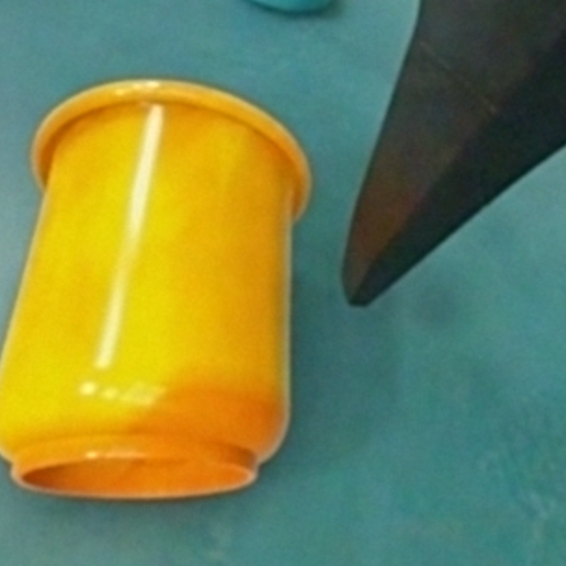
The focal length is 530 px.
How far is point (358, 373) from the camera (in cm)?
13.6
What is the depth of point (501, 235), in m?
0.183
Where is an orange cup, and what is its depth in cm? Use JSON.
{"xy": [157, 315], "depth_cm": 7.8}
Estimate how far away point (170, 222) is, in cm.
8.7
